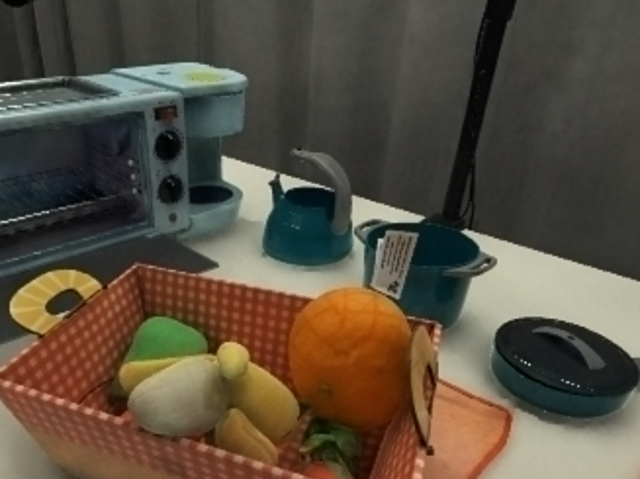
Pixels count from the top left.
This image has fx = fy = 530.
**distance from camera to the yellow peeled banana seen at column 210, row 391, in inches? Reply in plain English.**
The yellow peeled banana seen at column 210, row 391 has a depth from the camera of 10.9 inches.

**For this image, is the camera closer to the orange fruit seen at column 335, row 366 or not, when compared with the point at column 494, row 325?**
yes

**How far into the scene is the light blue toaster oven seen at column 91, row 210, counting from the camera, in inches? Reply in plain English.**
In camera coordinates, the light blue toaster oven seen at column 91, row 210 has a depth of 26.0 inches.

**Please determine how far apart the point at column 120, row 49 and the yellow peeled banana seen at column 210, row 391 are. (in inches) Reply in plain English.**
distance from the point at column 120, row 49 to the yellow peeled banana seen at column 210, row 391 is roughly 65.6 inches

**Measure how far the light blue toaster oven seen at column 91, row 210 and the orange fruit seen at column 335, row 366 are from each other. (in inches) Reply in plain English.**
distance from the light blue toaster oven seen at column 91, row 210 to the orange fruit seen at column 335, row 366 is roughly 18.4 inches

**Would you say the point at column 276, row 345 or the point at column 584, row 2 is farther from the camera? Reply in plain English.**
Measured from the camera, the farther of the point at column 276, row 345 and the point at column 584, row 2 is the point at column 584, row 2.

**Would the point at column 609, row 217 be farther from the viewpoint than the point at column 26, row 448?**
yes

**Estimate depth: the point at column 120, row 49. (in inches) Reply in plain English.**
Along the camera's viewing axis, the point at column 120, row 49 is 66.3 inches out.

